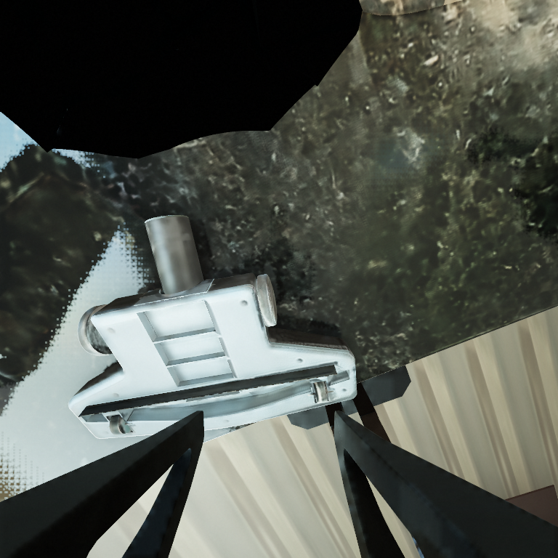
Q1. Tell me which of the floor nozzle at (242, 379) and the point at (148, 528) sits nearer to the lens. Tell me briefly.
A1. The point at (148, 528), it seems.

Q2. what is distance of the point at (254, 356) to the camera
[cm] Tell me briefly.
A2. It's about 16.0 cm away.

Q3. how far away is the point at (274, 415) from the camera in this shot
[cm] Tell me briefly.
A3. I'd say 18.9 cm.

